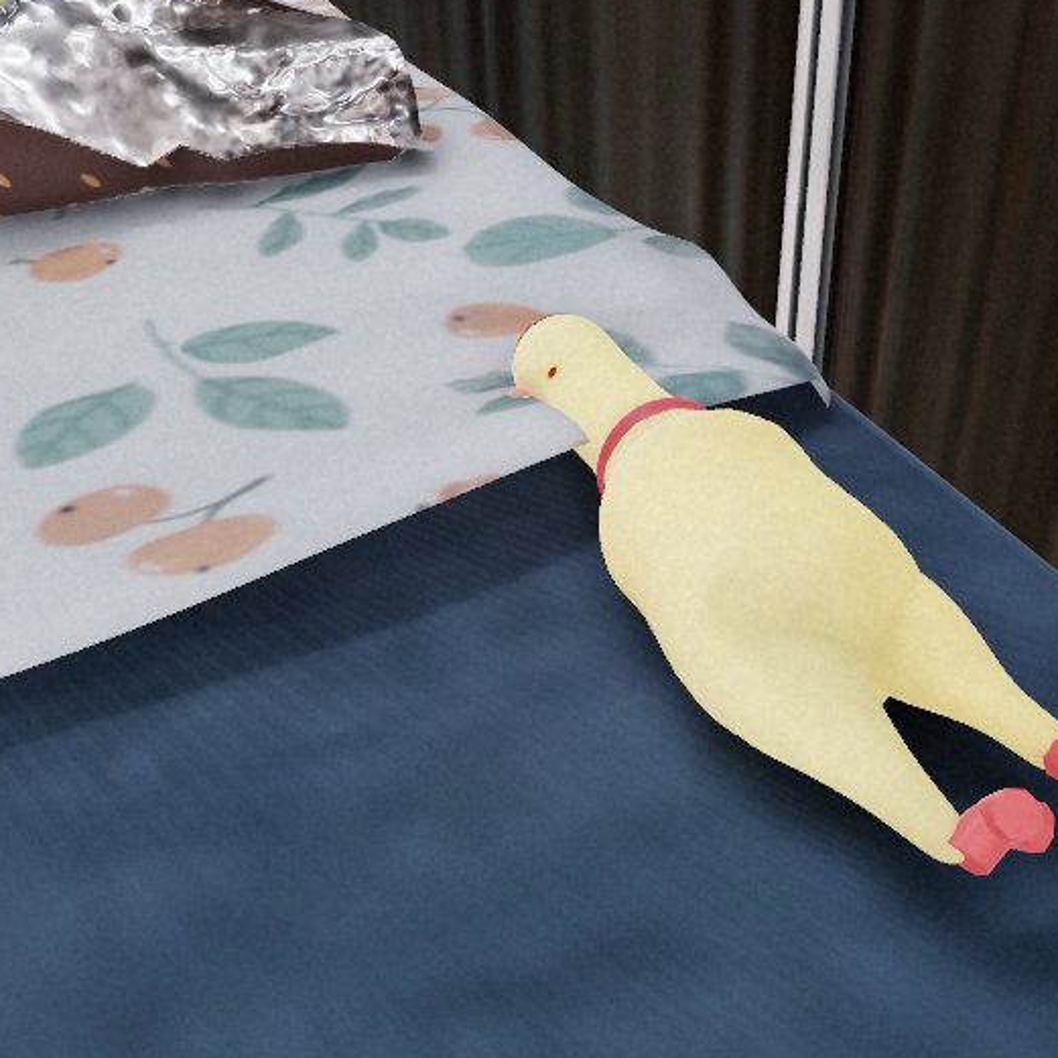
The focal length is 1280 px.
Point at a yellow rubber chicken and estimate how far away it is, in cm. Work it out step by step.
Pixel: (760, 654)
Endpoints: (701, 706), (873, 515)
Apparent size = √((873 - 701)² + (706 - 515)²) = 257 px
True size ≈ 3.5 cm
Depth = focal length · true size / apparent size = 1280 · 3.5 / 257 = 17.4 cm
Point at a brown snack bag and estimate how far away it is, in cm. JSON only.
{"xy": [45, 104], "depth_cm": 33.5}
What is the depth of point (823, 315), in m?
0.683
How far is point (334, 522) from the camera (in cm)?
20.8
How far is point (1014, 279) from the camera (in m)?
0.550
